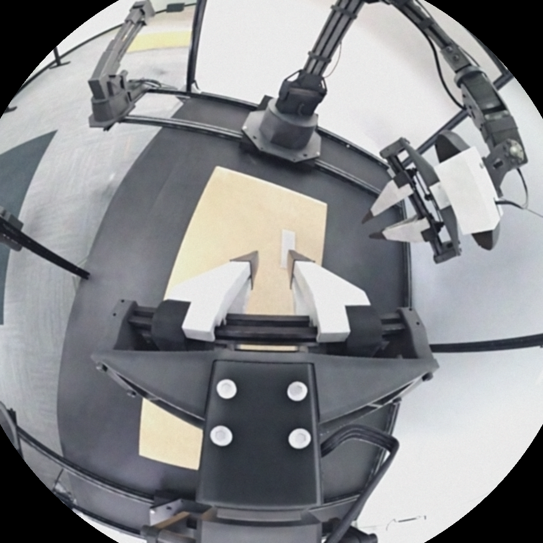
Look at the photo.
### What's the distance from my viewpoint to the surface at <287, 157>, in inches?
17.3 inches

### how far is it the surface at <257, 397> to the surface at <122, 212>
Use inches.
17.5 inches

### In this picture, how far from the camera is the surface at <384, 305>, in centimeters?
46.6 centimeters

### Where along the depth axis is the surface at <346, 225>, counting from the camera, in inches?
19.3 inches

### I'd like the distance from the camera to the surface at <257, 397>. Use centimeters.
4.8 centimeters

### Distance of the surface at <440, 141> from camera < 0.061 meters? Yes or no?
no

